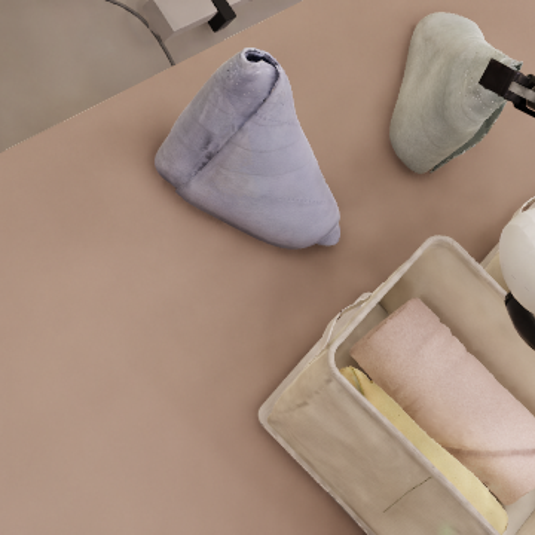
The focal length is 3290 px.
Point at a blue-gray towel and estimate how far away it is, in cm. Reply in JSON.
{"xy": [442, 52], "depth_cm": 331.8}
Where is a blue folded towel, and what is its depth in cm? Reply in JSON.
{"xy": [275, 183], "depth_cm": 313.8}
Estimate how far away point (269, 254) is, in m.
3.20
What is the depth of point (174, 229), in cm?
314.9
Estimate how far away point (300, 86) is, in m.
3.31
